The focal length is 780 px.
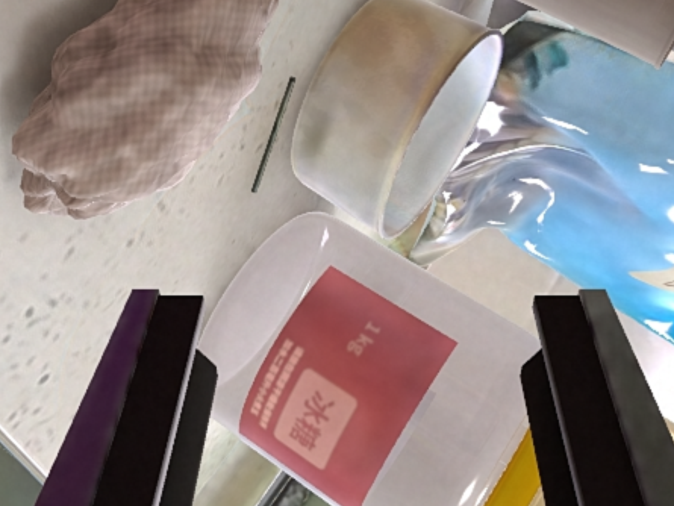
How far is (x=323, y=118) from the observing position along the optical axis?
1.196 ft

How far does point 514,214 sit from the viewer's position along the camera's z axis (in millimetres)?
623

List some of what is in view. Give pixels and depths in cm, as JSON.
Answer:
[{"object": "short beige cylinder", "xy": [396, 59], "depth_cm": 35.2}]

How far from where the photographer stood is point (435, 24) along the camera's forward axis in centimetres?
36.2

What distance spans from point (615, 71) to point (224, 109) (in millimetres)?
283

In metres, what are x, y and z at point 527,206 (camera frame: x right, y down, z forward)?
(0.155, -0.038, 0.625)

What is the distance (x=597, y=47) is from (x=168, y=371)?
1.249ft

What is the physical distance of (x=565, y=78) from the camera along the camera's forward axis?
435 millimetres

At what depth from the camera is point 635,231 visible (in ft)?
1.783

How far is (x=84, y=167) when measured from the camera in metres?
0.204

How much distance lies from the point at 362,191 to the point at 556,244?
34.2cm

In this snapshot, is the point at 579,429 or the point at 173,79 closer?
the point at 579,429

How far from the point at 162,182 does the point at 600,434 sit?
0.515 feet

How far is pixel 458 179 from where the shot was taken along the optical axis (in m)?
0.525

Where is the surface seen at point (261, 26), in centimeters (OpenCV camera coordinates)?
(-2.2, -6.8, 23.2)

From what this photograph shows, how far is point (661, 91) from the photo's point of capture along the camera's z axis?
42.9cm

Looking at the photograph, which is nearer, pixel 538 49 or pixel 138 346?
pixel 138 346

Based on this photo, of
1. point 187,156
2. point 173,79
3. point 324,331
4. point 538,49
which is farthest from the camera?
point 538,49
